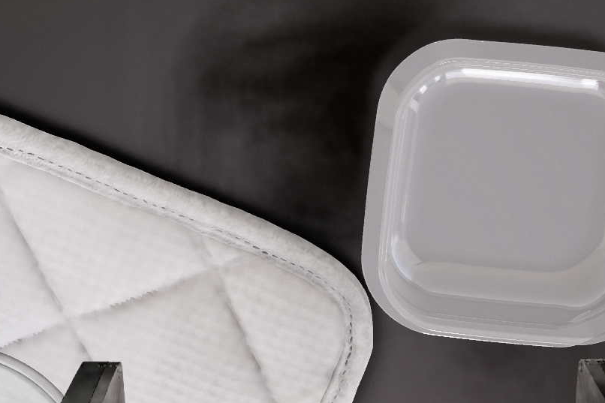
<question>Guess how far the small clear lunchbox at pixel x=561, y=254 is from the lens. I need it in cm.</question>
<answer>About 33.5 centimeters.</answer>
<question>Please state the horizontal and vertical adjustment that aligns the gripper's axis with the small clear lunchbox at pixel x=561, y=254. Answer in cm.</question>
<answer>Right: 7.4 centimeters / down: 2.1 centimeters.</answer>
